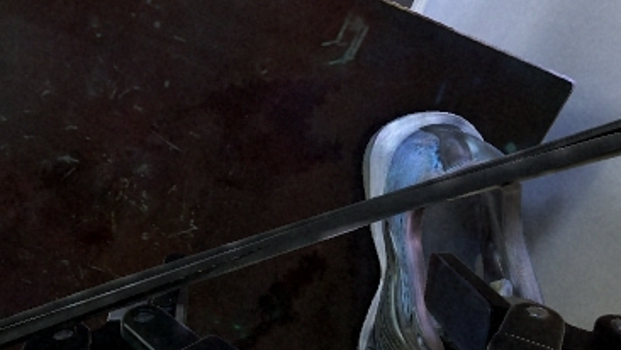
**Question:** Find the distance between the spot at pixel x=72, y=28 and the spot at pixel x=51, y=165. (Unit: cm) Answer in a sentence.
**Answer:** The distance from the spot at pixel x=72, y=28 to the spot at pixel x=51, y=165 is 10.6 centimetres.

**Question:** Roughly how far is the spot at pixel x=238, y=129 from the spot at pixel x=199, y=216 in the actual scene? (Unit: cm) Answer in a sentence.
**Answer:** The segment joining the spot at pixel x=238, y=129 and the spot at pixel x=199, y=216 has a length of 7.4 centimetres.

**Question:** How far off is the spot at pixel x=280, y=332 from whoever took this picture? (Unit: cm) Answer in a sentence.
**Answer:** Along the camera's viewing axis, the spot at pixel x=280, y=332 is 36.9 centimetres out.

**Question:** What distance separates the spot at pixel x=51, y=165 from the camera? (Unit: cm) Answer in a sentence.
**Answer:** The spot at pixel x=51, y=165 is at a depth of 32.7 centimetres.

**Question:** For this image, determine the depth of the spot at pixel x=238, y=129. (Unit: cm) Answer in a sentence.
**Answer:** The camera sees the spot at pixel x=238, y=129 at a depth of 33.8 centimetres.

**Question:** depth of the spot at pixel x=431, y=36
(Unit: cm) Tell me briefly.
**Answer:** The depth of the spot at pixel x=431, y=36 is 34.2 centimetres.

